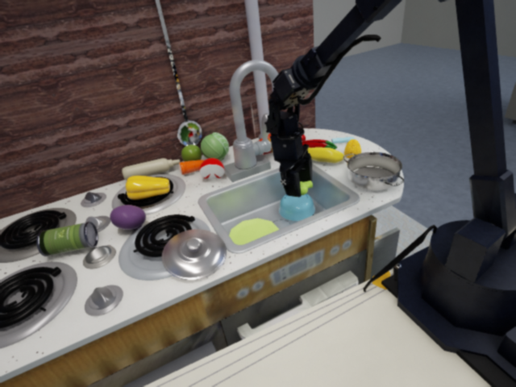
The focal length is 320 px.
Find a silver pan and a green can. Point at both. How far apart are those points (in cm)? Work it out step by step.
Silver pan: pixel (364, 172), depth ≈ 65.0 cm
Green can: pixel (48, 247), depth ≈ 52.7 cm
Offset across the image ≈ 56.8 cm
Depth offset = 65.0 - 52.7 = 12.3 cm
Straight-line distance = √(offset across the image² + depth offset²) = √(56.8² + 12.3²) = 58.1 cm
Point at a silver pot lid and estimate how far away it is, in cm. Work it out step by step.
Position in the image: (188, 252)
Opposite edges: (162, 254), (226, 254)
Apparent span = 226 - 162 = 64 px
Real span ≈ 9.7 cm
Distance = focal length × real span / apparent span = 320 × 9.7 / 64 = 48.5 cm
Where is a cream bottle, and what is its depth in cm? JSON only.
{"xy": [139, 170], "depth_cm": 72.3}
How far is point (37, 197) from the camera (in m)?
0.69
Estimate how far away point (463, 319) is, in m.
0.33
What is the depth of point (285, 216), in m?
0.66
